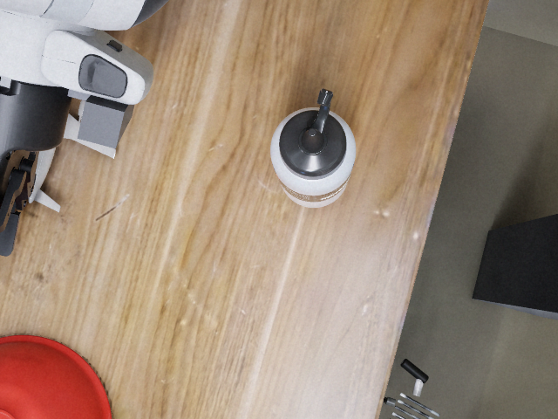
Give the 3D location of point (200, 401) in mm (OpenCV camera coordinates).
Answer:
(-68, 167, 651)

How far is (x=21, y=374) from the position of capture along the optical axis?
61.3cm

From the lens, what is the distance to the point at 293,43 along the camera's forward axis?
0.67 m

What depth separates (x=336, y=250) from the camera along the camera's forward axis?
25.84 inches

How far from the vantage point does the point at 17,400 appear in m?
0.60

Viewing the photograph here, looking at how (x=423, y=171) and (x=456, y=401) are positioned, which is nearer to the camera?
(x=423, y=171)

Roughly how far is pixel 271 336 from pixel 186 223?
0.12 m

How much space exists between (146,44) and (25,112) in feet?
0.73

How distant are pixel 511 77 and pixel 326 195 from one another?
1.10 metres

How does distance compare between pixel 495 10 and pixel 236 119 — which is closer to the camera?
pixel 236 119

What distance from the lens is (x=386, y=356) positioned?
2.121 feet

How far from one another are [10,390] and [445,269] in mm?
1064

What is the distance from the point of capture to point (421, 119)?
0.66m

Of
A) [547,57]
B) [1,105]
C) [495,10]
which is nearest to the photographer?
[1,105]

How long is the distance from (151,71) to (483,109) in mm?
1144

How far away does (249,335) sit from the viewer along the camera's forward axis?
0.65 m

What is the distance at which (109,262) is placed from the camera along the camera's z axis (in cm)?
66.6

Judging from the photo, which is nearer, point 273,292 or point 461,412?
point 273,292

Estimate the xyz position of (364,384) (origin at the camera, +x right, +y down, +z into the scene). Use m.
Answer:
(0.073, 0.150, 0.645)

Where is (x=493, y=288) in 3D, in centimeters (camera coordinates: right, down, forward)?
(38.3, 14.1, 134.6)

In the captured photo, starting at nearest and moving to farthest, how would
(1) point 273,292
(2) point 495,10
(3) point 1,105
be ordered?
(3) point 1,105
(1) point 273,292
(2) point 495,10

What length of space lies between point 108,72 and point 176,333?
266mm

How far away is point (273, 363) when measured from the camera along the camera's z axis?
651 mm
